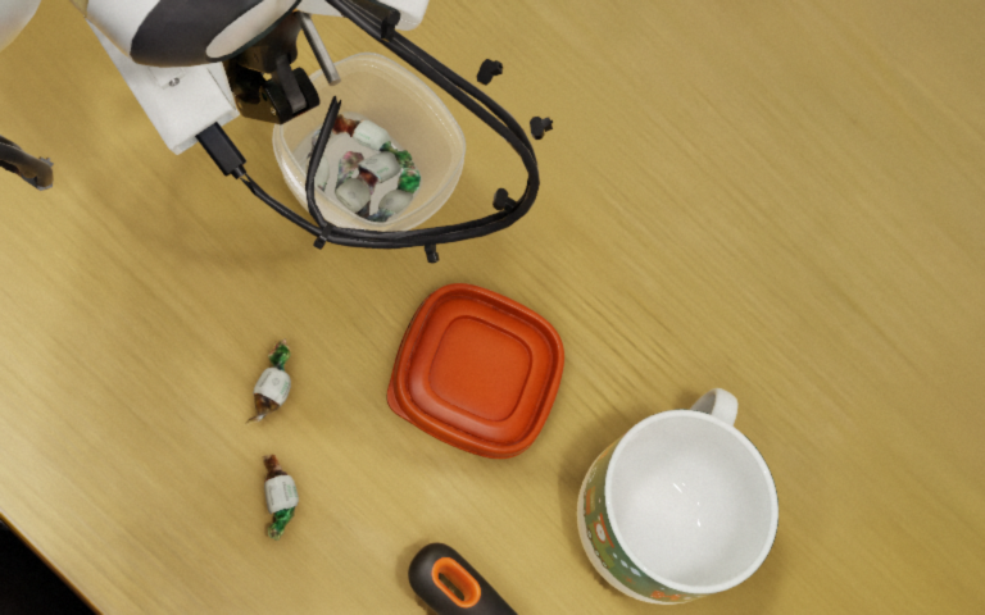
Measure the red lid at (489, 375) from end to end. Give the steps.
True span: about 11.4 cm
Edge pixels: (402, 338), (553, 403)
Span in pixels = sqrt((553 - 402)^2 + (403 - 338)^2) = 164 px
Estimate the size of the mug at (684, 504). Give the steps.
True span: about 13.3 cm
Edge pixels: (584, 551), (768, 465)
Span in pixels = sqrt((768 - 584)^2 + (551 - 465)^2) = 203 px
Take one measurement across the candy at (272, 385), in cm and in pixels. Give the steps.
True span: about 5.5 cm
Edge pixels: (258, 421), (289, 347)
Span in pixels = sqrt((289 - 258)^2 + (421 - 347)^2) = 80 px
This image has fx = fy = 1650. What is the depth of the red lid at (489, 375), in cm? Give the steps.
Distance from the camera = focal length * true span / span in pixels = 1650 * 11.4 / 164 = 114.7 cm
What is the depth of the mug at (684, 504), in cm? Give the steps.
Distance from the camera = focal length * true span / span in pixels = 1650 * 13.3 / 203 = 108.1 cm
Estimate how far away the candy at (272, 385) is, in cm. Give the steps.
Distance from the camera = focal length * true span / span in pixels = 1650 * 5.5 / 80 = 113.4 cm
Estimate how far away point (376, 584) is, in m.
1.07
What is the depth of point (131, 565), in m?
1.03
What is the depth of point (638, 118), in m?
1.25
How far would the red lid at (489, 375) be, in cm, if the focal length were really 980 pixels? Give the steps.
Distance from the camera = focal length * true span / span in pixels = 980 * 11.4 / 164 = 68.1 cm
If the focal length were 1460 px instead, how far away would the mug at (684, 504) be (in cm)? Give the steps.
Distance from the camera = focal length * true span / span in pixels = 1460 * 13.3 / 203 = 95.7 cm
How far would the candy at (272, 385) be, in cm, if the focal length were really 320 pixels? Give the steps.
Distance from the camera = focal length * true span / span in pixels = 320 * 5.5 / 80 = 22.0 cm
